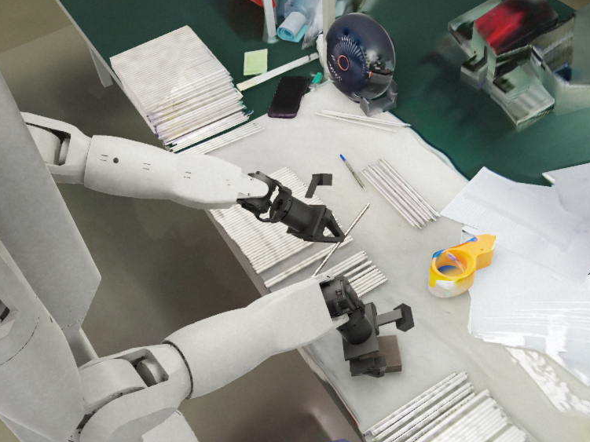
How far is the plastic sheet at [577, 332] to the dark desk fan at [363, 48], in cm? 84 centimeters
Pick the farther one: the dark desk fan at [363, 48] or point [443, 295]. the dark desk fan at [363, 48]
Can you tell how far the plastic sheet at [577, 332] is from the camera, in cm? 142 centimeters
